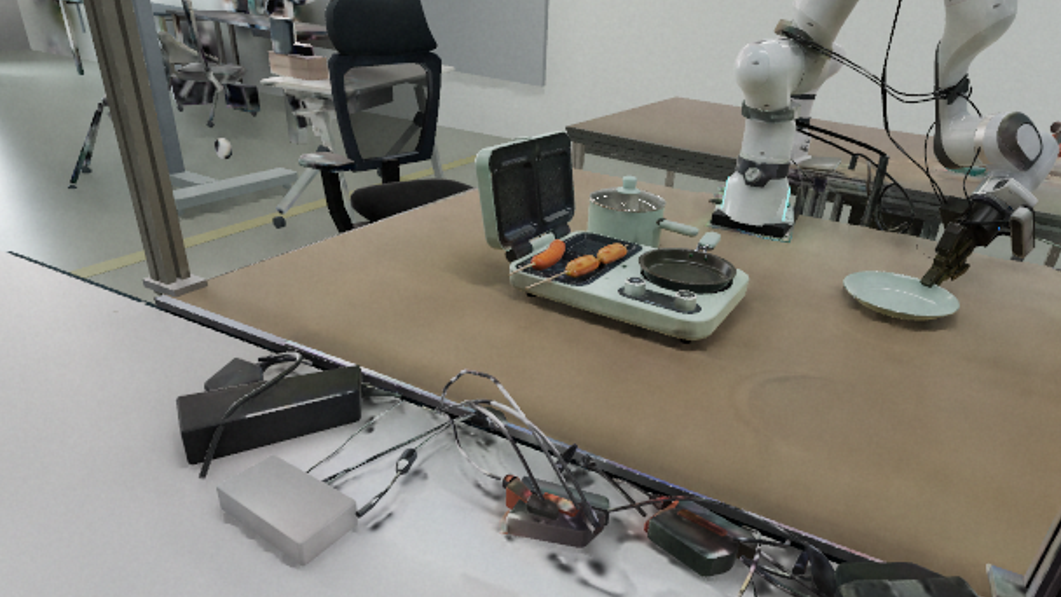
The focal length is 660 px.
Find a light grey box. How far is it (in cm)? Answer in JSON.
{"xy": [274, 500], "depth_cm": 62.5}
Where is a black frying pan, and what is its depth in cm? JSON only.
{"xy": [681, 264], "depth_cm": 118.2}
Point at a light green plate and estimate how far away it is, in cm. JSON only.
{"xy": [899, 295], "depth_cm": 124.6}
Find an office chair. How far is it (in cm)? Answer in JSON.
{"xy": [386, 194], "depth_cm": 247.9}
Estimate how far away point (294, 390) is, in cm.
76.4
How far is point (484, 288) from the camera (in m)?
1.140
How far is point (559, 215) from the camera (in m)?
1.238
